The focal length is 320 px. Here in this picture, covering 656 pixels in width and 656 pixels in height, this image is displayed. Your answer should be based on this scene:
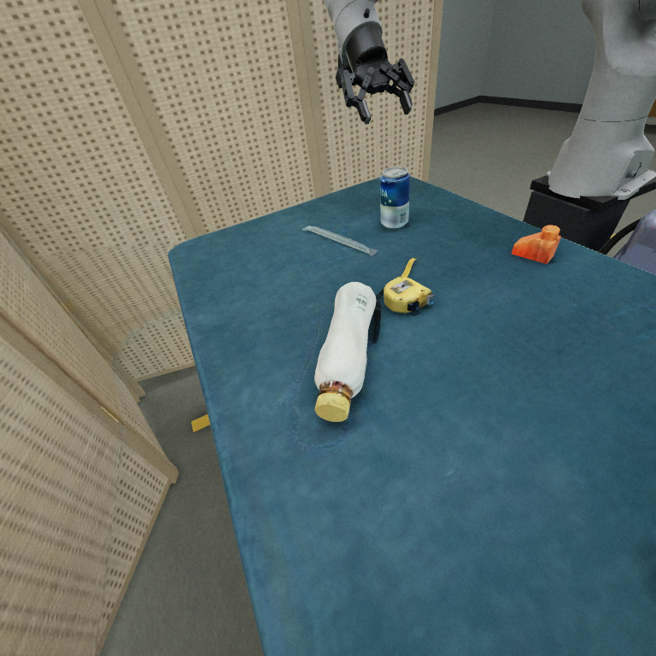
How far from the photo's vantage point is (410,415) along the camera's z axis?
0.394 metres

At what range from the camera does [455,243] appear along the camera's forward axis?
0.657 meters

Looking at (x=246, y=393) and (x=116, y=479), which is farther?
(x=116, y=479)

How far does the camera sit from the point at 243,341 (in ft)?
1.739

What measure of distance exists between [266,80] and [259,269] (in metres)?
0.677

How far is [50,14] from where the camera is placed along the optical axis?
72.1cm

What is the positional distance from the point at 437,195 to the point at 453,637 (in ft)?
2.769

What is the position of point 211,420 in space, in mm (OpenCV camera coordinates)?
(-156, 124, 428)

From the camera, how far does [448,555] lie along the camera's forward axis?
0.290 meters

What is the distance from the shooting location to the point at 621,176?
650 mm

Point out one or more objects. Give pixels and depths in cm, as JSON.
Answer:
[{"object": "yellow tape measure", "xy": [402, 301], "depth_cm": 50.6}, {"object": "white bottle", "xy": [348, 325], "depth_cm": 43.6}, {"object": "blue drink can", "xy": [399, 176], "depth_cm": 65.5}, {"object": "thin translucent strip", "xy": [354, 244], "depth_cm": 68.4}]

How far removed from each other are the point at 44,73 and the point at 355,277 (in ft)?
2.979

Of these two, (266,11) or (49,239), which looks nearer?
(266,11)

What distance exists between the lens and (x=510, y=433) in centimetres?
36.2

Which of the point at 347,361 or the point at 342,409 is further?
the point at 347,361

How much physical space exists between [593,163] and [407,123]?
76.2 cm

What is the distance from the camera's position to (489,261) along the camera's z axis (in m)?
0.596

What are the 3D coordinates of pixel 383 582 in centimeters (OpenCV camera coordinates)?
(4.9, 22.4, 28.3)
